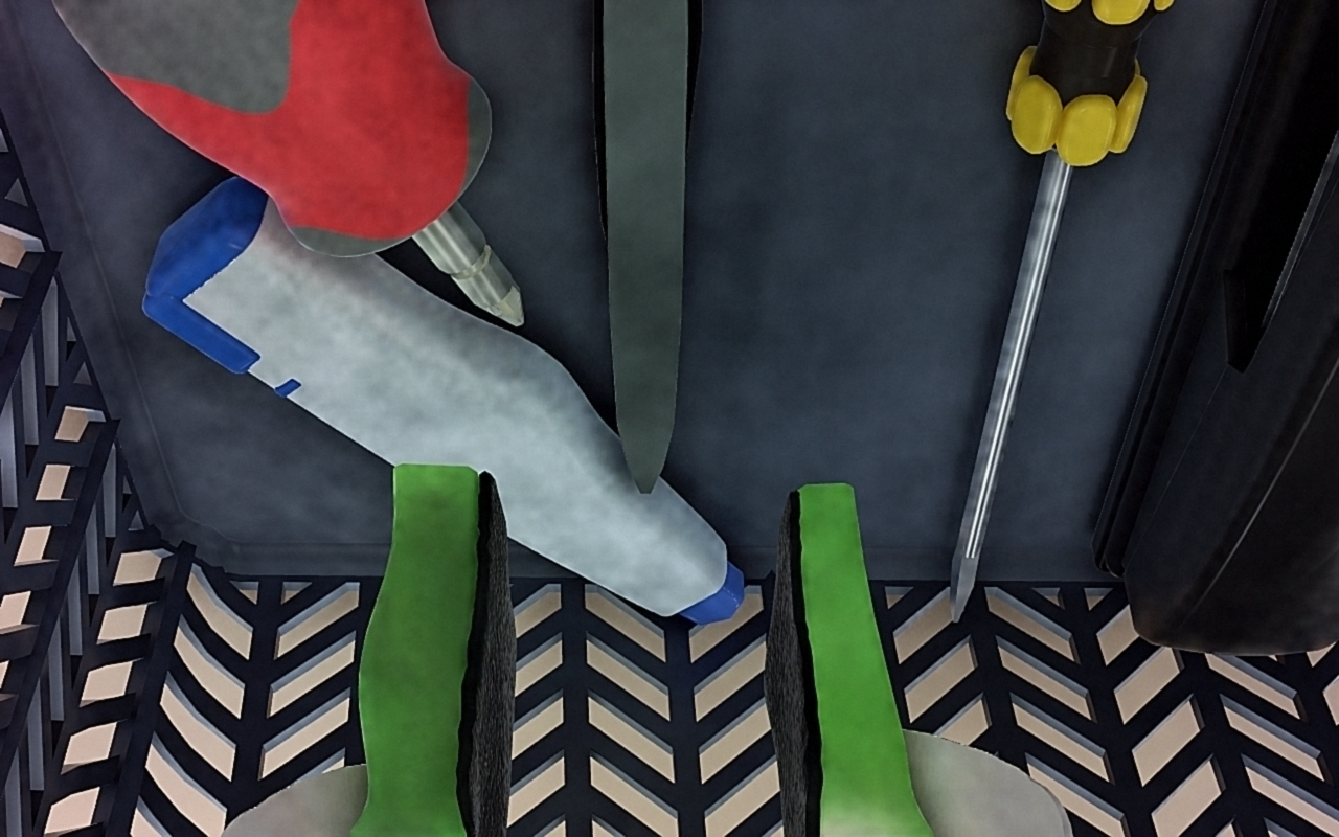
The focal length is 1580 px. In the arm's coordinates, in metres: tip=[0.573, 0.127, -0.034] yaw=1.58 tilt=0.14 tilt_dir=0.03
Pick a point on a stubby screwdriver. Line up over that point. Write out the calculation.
Stubby screwdriver: at (247, 95)
Going straight down, the gripper lands at: (645, 177)
Error right in the image ≈ -0.039 m
Error up in the image ≈ 0.026 m
Image right, in the arm's axes = (cos(yaw), sin(yaw)) = (cos(1.58), sin(1.58)) = (-0.009, 1.000)
Image up, in the arm's axes = (-sin(yaw), cos(yaw)) = (-1.000, -0.009)
Move = error right · image right + error up · image up = -0.039 · (-0.009, 1.000) + 0.026 · (-1.000, -0.009) = (-0.026, -0.039) m
Goal = tip + move = (0.573, 0.127) + (-0.026, -0.039) = (0.547, 0.088) m
Distance to move = √((-0.026)² + (-0.039)²) = 0.047 m
Lined up to begin with (within 0.02 m)? 0.047 ≥ 0.02, so no
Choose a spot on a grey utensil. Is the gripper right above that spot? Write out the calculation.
Grey utensil: at (648, 361)
Going straight down, the gripper lands at: (645, 177)
Error right in the image ≈ 0.001 m
Error up in the image ≈ -0.031 m
Image right, in the arm's axes = (cos(yaw), sin(yaw)) = (cos(1.58), sin(1.58)) = (-0.009, 1.000)
Image up, in the arm's axes = (-sin(yaw), cos(yaw)) = (-1.000, -0.009)
Move = error right · image right + error up · image up = 0.001 · (-0.009, 1.000) + (-0.031) · (-1.000, -0.009) = (0.031, 0.001) m
Goal = tip + move = (0.573, 0.127) + (0.031, 0.001) = (0.604, 0.128) m
Distance to move = √(0.031² + 0.001²) = 0.031 m
Lined up (within 0.02 m)? 0.031 ≥ 0.02, so no
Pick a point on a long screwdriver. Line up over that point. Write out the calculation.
Long screwdriver: at (1094, 49)
Going straight down, the gripper lands at: (645, 177)
Error right in the image ≈ 0.051 m
Error up in the image ≈ 0.017 m
Image right, in the arm's axes = (cos(yaw), sin(yaw)) = (cos(1.58), sin(1.58)) = (-0.009, 1.000)
Image up, in the arm's axes = (-sin(yaw), cos(yaw)) = (-1.000, -0.009)
Move = error right · image right + error up · image up = 0.051 · (-0.009, 1.000) + 0.017 · (-1.000, -0.009) = (-0.017, 0.051) m
Goal = tip + move = (0.573, 0.127) + (-0.017, 0.051) = (0.556, 0.178) m
Distance to move = √((-0.017)² + 0.051²) = 0.054 m
Lined up to begin with (within 0.02 m)? 0.054 ≥ 0.02, so no
